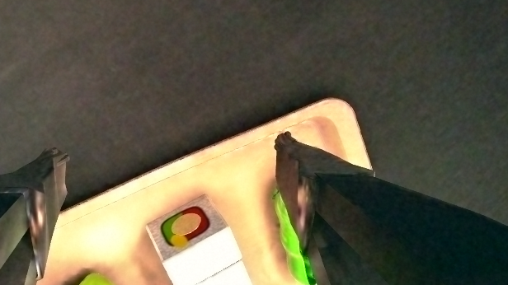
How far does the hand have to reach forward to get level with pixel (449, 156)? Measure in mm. ~158mm
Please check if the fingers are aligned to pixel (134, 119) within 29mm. no
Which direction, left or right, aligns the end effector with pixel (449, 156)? right
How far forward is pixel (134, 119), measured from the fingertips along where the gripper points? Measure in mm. ~117mm
